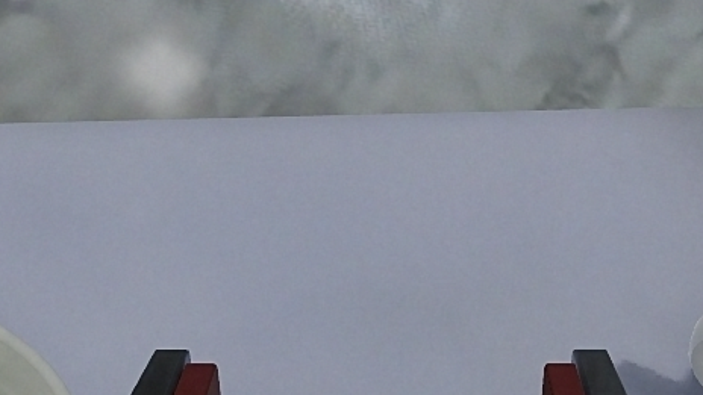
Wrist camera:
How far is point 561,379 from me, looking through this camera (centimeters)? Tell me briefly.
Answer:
Estimated at 8.6 cm.
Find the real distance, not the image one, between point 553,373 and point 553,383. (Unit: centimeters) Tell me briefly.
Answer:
Around 0.2 cm, point to point.
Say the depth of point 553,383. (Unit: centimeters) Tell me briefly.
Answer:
8.6 cm or so.
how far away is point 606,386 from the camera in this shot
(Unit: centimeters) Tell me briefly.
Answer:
Approximately 8.4 cm.
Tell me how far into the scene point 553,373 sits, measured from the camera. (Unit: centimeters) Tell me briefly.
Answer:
Around 8.7 cm.
